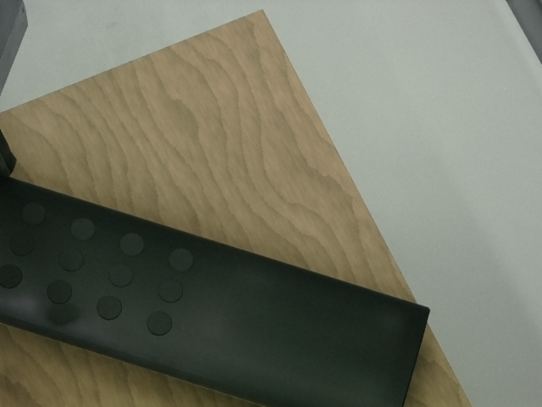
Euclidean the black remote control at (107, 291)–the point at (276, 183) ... 0.07 m
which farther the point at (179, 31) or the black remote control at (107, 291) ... the point at (179, 31)
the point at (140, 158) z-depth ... 0.54 m
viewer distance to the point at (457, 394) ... 0.52 m
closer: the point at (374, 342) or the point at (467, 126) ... the point at (374, 342)
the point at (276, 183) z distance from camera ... 0.54 m
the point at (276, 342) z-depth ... 0.49 m
